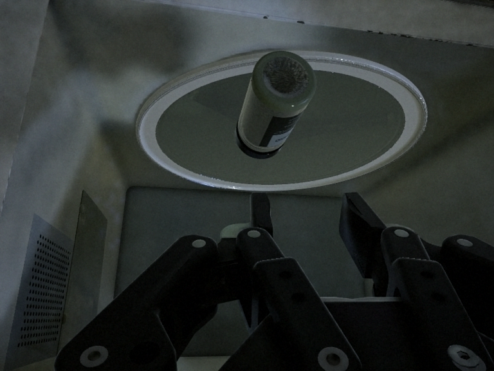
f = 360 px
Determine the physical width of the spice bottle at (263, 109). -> Approximately 42 mm.
